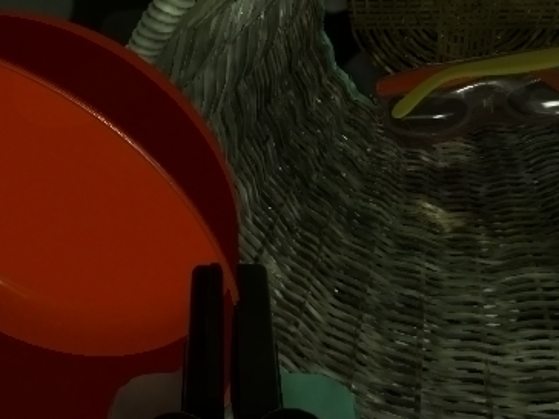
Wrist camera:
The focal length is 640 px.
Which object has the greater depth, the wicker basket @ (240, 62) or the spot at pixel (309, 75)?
The spot at pixel (309, 75)
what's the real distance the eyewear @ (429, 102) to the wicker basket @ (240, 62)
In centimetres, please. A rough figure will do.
17 cm
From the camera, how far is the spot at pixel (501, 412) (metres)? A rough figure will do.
0.32 m
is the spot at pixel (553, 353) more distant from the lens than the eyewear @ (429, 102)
No
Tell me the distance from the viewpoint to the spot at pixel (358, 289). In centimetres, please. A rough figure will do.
36 cm
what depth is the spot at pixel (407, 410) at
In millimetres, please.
318 mm
